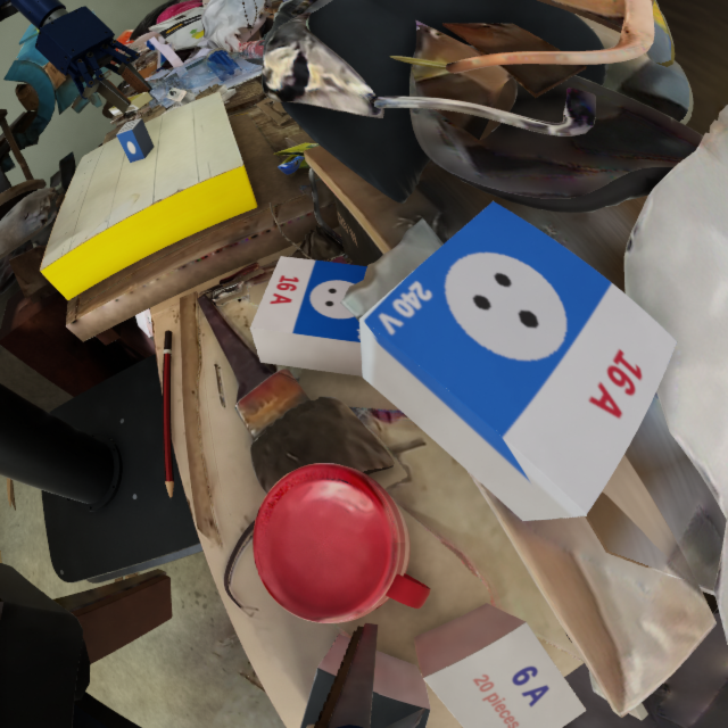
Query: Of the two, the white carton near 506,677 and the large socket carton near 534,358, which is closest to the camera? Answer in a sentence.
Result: For the white carton near 506,677 versus the large socket carton near 534,358, closer to the camera is the large socket carton.
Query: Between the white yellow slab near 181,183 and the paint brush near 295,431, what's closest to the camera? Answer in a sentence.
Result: Between the white yellow slab near 181,183 and the paint brush near 295,431, the one closer to the camera is the paint brush.
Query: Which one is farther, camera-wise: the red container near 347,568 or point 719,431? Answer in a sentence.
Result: Between the red container near 347,568 and point 719,431, the object deeper in the scene is the red container near 347,568.
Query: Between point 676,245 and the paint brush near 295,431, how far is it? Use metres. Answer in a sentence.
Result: Point 676,245 lies at a distance from the paint brush near 295,431 of about 0.225 m.
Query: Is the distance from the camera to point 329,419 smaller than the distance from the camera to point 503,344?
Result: no
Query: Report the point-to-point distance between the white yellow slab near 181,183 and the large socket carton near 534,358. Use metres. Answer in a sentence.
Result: The vector from the white yellow slab near 181,183 to the large socket carton near 534,358 has a length of 0.355 m.
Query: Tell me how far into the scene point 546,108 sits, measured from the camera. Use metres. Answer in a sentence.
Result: In this image, the depth of point 546,108 is roughly 0.114 m.
